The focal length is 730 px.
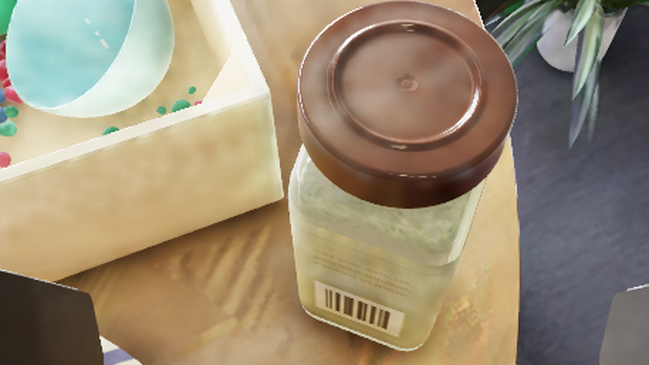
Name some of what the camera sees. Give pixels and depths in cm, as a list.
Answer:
- teal scoop (90,67): 27.0 cm

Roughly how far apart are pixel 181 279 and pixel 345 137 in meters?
0.120

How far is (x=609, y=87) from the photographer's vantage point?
107.5 centimetres

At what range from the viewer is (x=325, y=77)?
0.146 meters

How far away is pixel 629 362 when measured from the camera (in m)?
0.083

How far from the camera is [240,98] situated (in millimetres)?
197

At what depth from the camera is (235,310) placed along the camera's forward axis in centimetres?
23.5

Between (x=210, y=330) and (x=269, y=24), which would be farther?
(x=269, y=24)

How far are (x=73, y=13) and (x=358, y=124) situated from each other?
166 mm

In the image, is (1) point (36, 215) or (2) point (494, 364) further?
(2) point (494, 364)

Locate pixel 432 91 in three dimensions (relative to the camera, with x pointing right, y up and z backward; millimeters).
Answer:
(21, 18, -145)

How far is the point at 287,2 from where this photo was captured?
0.974ft

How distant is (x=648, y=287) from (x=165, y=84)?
0.724 feet

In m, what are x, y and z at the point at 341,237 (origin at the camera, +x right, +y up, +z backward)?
(0.004, -0.013, -0.168)

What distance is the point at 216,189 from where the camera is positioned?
9.04 inches

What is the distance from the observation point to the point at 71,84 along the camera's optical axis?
10.37 inches

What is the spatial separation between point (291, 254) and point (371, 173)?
112mm
